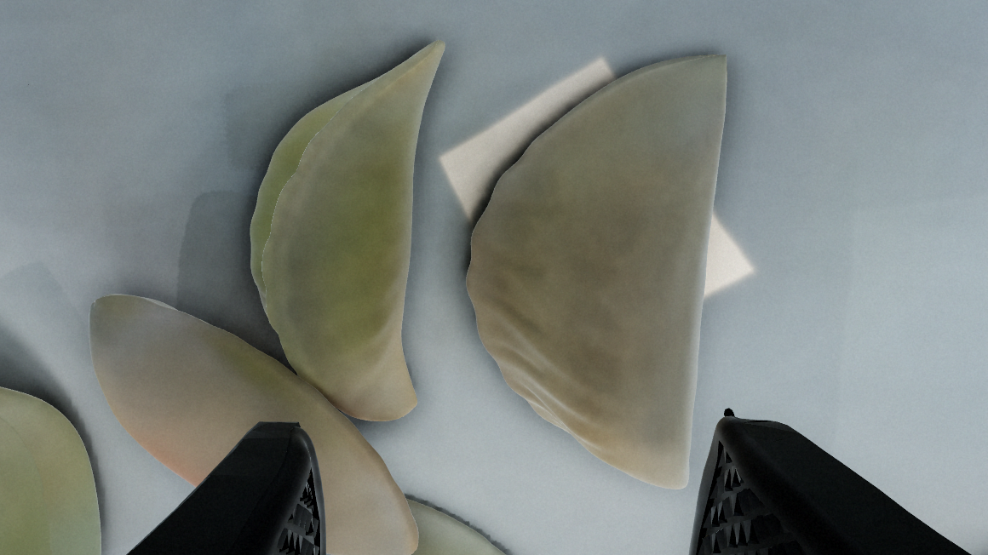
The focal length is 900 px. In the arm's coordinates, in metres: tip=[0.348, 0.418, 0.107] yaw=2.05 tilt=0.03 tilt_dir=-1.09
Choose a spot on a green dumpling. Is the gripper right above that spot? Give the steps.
Green dumpling: pixel (329, 247)
Spot straight below the gripper: (496, 331)
Gap right in the picture ≈ -0.019 m
Gap up in the picture ≈ 0.017 m
Picture right, in the arm's axes = (cos(yaw), sin(yaw)) = (cos(2.05), sin(2.05)) = (-0.461, 0.887)
Picture up, in the arm's axes = (-sin(yaw), cos(yaw)) = (-0.887, -0.461)
Move = gap right × picture right + gap up × picture up = -0.019 × (-0.461, 0.887) + 0.017 × (-0.887, -0.461) = (-0.006, -0.025) m
New position = tip + move = (0.348, 0.418) + (-0.006, -0.025) = (0.342, 0.393) m
Length of the move = √((-0.006)² + (-0.025)²) = 0.026 m
Lined up (within 0.02 m)? 0.026 ≥ 0.02, so no
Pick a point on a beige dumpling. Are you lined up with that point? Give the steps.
Beige dumpling: pixel (634, 255)
Spot straight below the gripper: (496, 331)
Gap right in the picture ≈ 0.014 m
Gap up in the picture ≈ 0.018 m
Picture right, in the arm's axes = (cos(yaw), sin(yaw)) = (cos(2.05), sin(2.05)) = (-0.461, 0.887)
Picture up, in the arm's axes = (-sin(yaw), cos(yaw)) = (-0.887, -0.461)
Move = gap right × picture right + gap up × picture up = 0.014 × (-0.461, 0.887) + 0.018 × (-0.887, -0.461) = (-0.022, 0.004) m
New position = tip + move = (0.348, 0.418) + (-0.022, 0.004) = (0.326, 0.422) m
Length of the move = √((-0.022)² + 0.004²) = 0.022 m
Lined up (within 0.02 m)? 0.022 ≥ 0.02, so no
